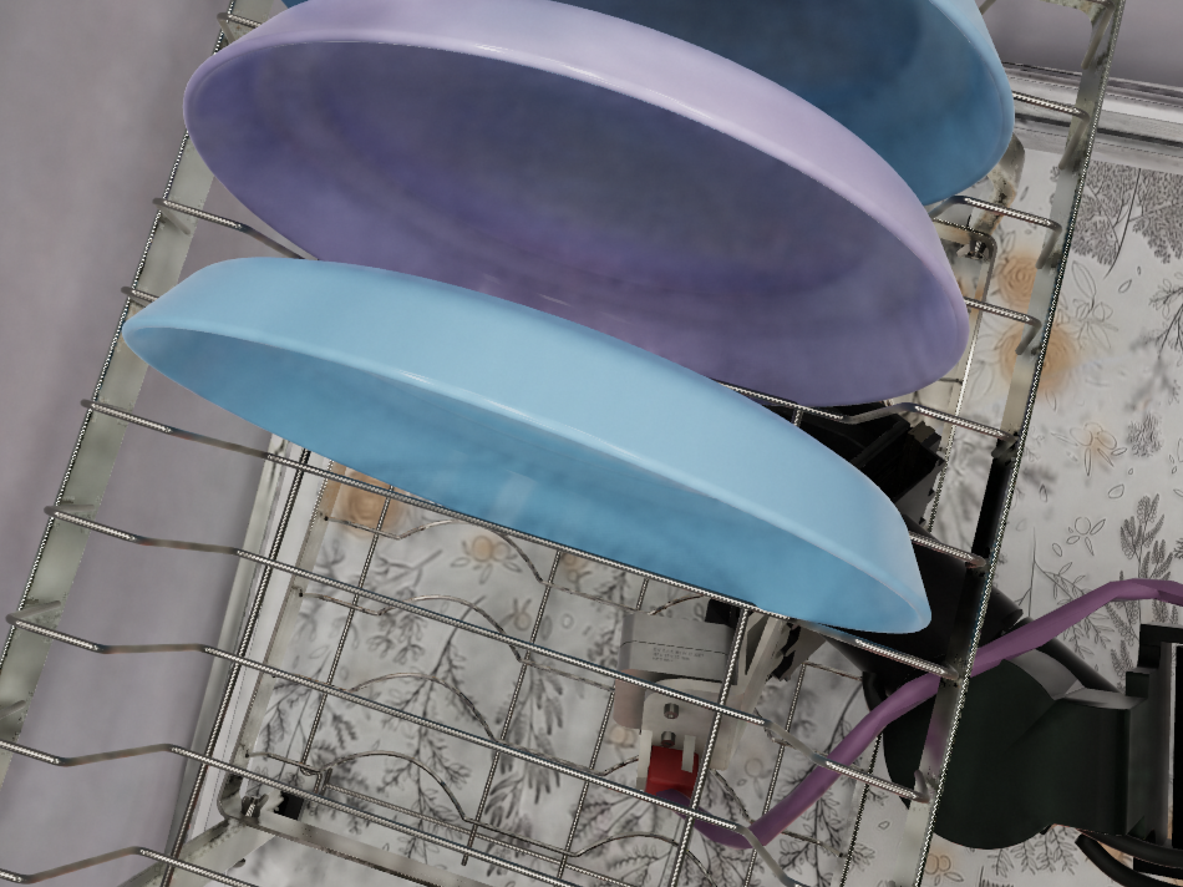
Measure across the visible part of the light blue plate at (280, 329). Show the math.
Real span ≈ 16.2 cm
Edges: (159, 297), (912, 548)
Apparent span = √((912 - 159)² + (548 - 297)²) = 794 px
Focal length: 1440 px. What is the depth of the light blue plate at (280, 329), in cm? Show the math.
Distance from the camera = focal length · real span / apparent span = 1440 · 16.2 / 794 = 29.4 cm
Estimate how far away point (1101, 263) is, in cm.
75.2
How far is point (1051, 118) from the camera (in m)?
0.787
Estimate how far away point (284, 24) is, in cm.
30.1
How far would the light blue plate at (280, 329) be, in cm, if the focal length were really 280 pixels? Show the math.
Distance from the camera = focal length · real span / apparent span = 280 · 16.2 / 794 = 5.7 cm
